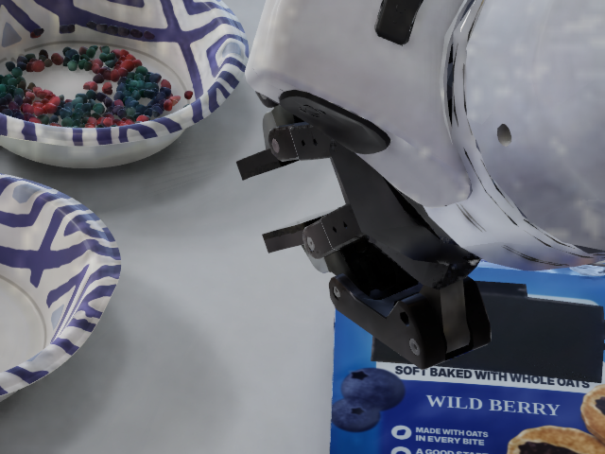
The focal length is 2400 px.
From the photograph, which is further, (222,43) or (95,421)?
(222,43)

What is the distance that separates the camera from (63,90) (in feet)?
3.61

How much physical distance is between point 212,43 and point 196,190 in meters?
0.08

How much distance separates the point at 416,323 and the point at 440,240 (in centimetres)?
6.0

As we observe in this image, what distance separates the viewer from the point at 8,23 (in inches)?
43.95

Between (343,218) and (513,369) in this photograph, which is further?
(513,369)

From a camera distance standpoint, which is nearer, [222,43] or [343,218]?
[343,218]

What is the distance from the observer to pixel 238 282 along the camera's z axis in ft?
3.30

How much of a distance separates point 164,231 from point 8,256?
0.240 feet

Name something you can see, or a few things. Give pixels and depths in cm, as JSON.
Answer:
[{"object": "stones", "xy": [41, 109], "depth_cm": 107.9}]

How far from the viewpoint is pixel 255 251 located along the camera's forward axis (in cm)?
102.2

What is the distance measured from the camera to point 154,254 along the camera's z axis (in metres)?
1.01

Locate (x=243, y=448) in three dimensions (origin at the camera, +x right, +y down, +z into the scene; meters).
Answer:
(-0.023, 0.086, 0.926)

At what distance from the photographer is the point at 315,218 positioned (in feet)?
2.70

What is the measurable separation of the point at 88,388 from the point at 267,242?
13.4cm

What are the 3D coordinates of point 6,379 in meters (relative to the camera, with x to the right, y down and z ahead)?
(-0.111, 0.057, 0.894)

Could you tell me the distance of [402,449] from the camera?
86.9 centimetres

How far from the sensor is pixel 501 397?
893 millimetres
